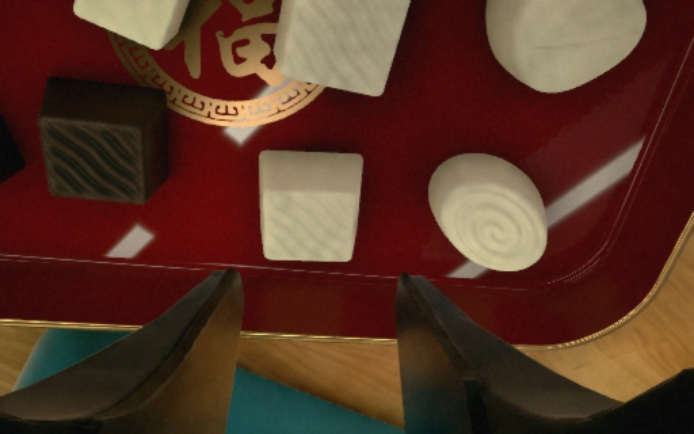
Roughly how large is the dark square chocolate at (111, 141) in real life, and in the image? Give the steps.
Physical span ≈ 3.0 cm
Opposite edges: (40, 135), (167, 147)
Span in the image = √((167 − 40)² + (147 − 135)²) = 128 px
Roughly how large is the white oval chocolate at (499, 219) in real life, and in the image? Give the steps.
Physical span ≈ 3.8 cm
Opposite edges: (442, 162), (538, 258)
Span in the image = √((538 − 442)² + (258 − 162)²) = 136 px
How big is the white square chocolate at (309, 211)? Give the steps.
Physical span ≈ 2.8 cm
Opposite edges: (308, 260), (311, 151)
Span in the image = √((311 − 308)² + (260 − 151)²) = 109 px
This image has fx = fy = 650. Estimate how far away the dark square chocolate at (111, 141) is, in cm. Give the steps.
Depth = focal length × physical span / span in the image = 650 × 3.0 / 128 = 15.2 cm
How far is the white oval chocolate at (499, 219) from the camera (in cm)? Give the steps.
Depth = focal length × physical span / span in the image = 650 × 3.8 / 136 = 18.2 cm
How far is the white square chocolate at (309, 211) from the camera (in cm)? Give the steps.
Depth = focal length × physical span / span in the image = 650 × 2.8 / 109 = 16.7 cm
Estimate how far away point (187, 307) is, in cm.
11.7
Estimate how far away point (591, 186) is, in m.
0.178
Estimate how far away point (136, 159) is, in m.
0.151
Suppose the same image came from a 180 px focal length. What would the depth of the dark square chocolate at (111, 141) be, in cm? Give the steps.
Depth = focal length × physical span / span in the image = 180 × 3.0 / 128 = 4.2 cm
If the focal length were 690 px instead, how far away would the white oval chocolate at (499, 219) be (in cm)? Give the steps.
Depth = focal length × physical span / span in the image = 690 × 3.8 / 136 = 19.3 cm
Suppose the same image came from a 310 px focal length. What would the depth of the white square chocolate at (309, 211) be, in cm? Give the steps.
Depth = focal length × physical span / span in the image = 310 × 2.8 / 109 = 8.0 cm
